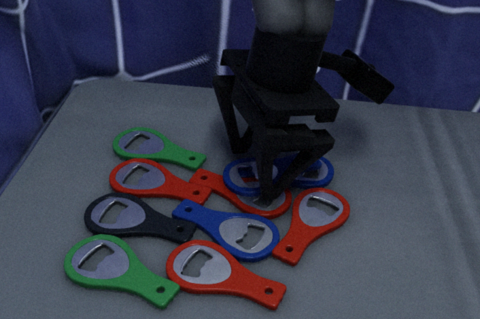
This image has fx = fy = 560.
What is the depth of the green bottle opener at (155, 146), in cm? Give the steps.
Real size ≈ 9.3 cm
Opposite edges: (113, 140), (205, 155)
Apparent size = √((205 - 113)² + (155 - 140)²) = 93 px
Distance = focal length · real size / apparent size = 560 · 9.3 / 93 = 56.0 cm
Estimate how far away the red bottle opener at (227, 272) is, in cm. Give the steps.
Real size ≈ 9.2 cm
Opposite edges: (167, 260), (284, 284)
Apparent size = √((284 - 167)² + (284 - 260)²) = 119 px
Distance = focal length · real size / apparent size = 560 · 9.2 / 119 = 43.3 cm
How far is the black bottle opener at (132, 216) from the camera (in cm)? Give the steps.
Real size ≈ 9.4 cm
Opposite edges: (85, 210), (196, 225)
Apparent size = √((196 - 85)² + (225 - 210)²) = 112 px
Distance = focal length · real size / apparent size = 560 · 9.4 / 112 = 47.0 cm
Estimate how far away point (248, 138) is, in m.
0.531
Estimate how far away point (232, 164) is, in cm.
51.4
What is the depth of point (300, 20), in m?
0.414
